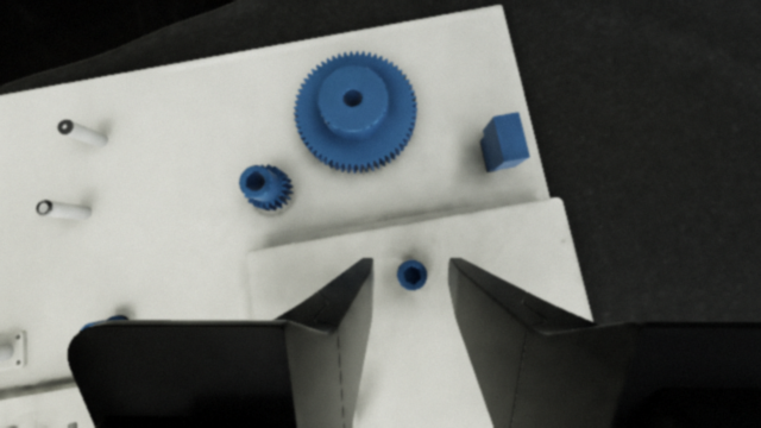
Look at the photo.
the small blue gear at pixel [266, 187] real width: 2.7 centimeters
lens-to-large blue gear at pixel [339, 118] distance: 13.8 centimeters
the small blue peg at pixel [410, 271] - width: 1.2 centimeters
